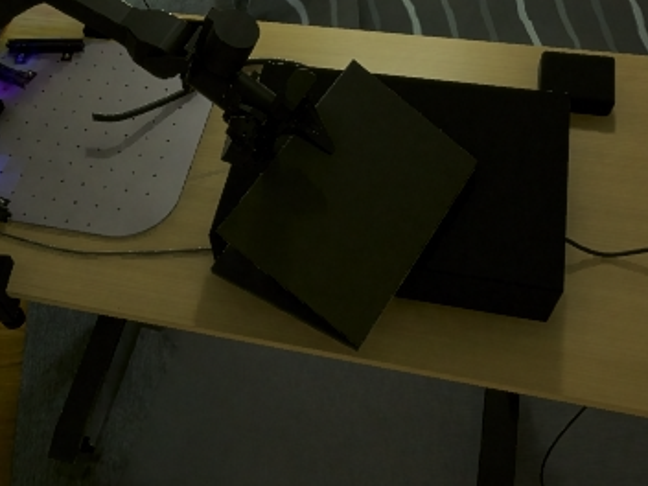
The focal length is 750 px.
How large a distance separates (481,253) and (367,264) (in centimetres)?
16.7

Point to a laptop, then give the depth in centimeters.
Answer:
(369, 203), 100.8 centimeters

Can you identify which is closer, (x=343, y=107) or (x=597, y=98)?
(x=343, y=107)

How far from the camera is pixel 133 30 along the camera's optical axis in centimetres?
92.8

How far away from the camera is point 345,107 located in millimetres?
1040

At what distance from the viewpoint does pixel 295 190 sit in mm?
970

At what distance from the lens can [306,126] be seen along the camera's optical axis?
3.147ft

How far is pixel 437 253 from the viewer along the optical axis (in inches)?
40.99

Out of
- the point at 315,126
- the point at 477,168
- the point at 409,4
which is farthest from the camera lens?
the point at 409,4

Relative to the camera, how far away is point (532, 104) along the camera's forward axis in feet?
3.90

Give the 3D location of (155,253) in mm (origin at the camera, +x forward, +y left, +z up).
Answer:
(1140, 262, -16)

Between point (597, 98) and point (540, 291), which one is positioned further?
point (597, 98)

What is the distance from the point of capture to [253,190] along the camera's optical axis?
947 mm

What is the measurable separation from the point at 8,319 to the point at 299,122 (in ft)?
1.87

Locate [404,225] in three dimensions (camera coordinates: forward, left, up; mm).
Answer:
(1018, -104, 23)

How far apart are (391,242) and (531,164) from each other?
0.26m

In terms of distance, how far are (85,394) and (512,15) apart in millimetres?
1597

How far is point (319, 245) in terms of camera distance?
960 millimetres
